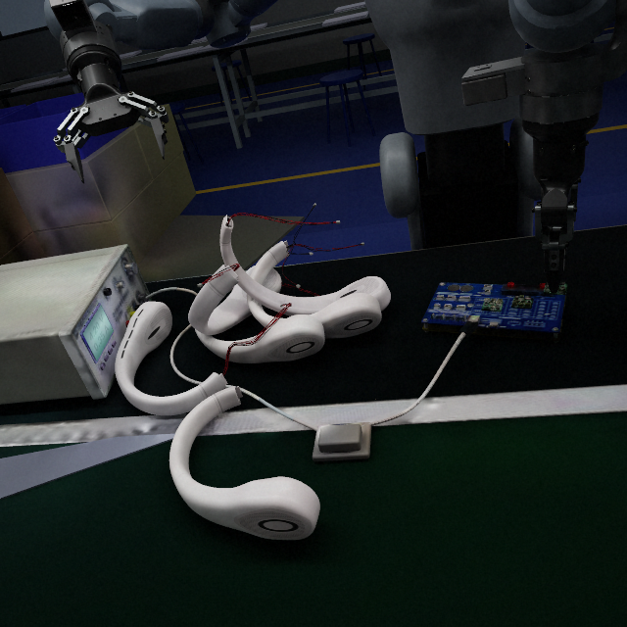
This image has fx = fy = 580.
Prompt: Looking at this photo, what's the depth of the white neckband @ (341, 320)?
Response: 75 centimetres.

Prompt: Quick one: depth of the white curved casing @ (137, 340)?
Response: 82 centimetres.

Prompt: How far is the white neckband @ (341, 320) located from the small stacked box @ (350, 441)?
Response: 20 centimetres.

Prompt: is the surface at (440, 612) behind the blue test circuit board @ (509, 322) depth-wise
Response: No.

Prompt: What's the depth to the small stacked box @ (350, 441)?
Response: 59 centimetres.

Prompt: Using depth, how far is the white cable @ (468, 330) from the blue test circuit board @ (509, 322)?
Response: 6 centimetres.

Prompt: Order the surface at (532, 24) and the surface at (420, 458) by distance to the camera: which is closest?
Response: The surface at (532, 24).

